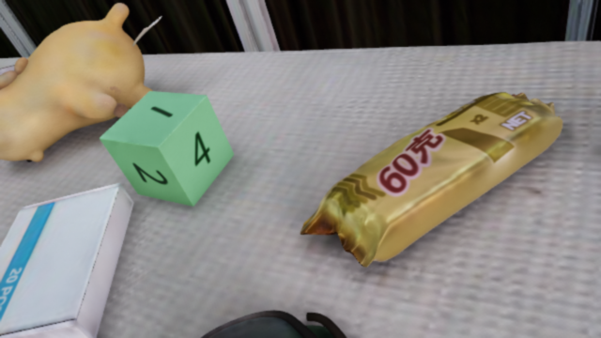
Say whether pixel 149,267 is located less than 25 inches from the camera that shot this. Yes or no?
Yes
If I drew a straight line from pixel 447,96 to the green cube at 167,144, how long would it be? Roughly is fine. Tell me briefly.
distance from pixel 447,96 to the green cube at 167,144 is roughly 9 inches
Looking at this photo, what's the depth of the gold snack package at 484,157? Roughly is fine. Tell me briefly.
The camera sees the gold snack package at 484,157 at a depth of 12 inches.
